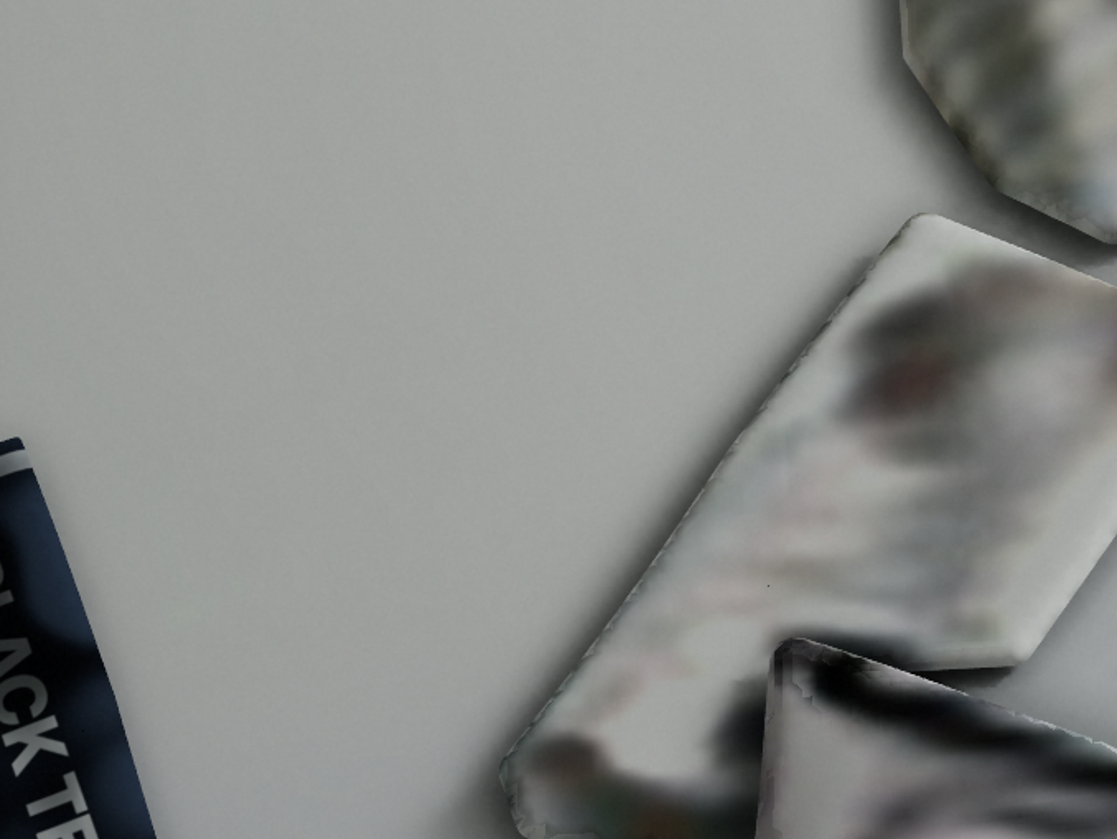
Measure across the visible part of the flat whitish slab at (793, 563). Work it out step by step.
Actual span ≈ 5.3 cm
Opposite edges: (699, 492), (934, 670)
Span in the image = √((934 − 699)² + (670 − 492)²) = 295 px
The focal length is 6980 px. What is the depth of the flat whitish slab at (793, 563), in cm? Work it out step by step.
Distance from the camera = focal length × actual span / span in the image = 6980 × 5.3 / 295 = 125.4 cm
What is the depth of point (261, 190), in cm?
125.9
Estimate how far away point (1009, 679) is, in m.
1.204
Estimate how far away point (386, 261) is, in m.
1.251
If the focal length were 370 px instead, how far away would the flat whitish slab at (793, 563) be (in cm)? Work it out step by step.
Distance from the camera = focal length × actual span / span in the image = 370 × 5.3 / 295 = 6.6 cm
